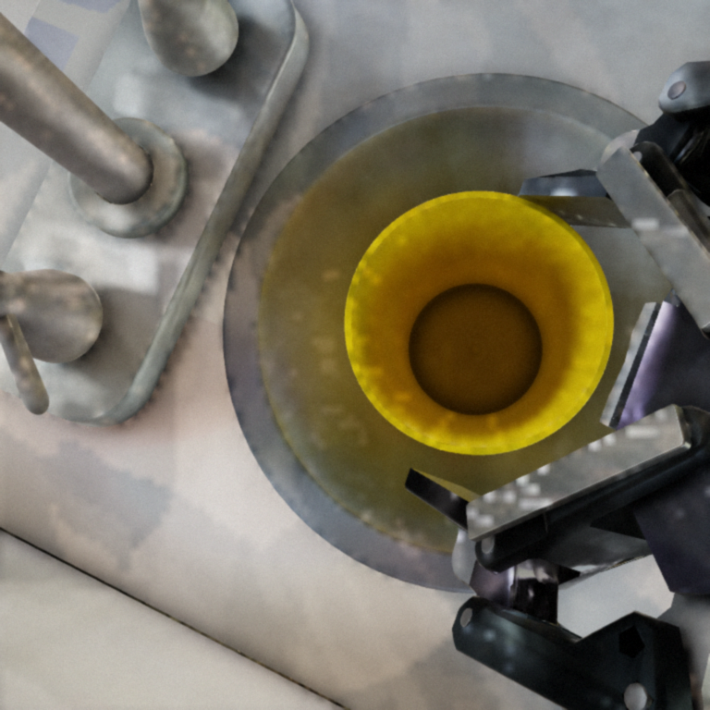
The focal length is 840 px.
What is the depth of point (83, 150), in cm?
22.2
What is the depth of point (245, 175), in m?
0.275
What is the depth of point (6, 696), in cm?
17.7
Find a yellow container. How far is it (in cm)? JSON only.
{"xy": [446, 310], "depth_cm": 32.7}
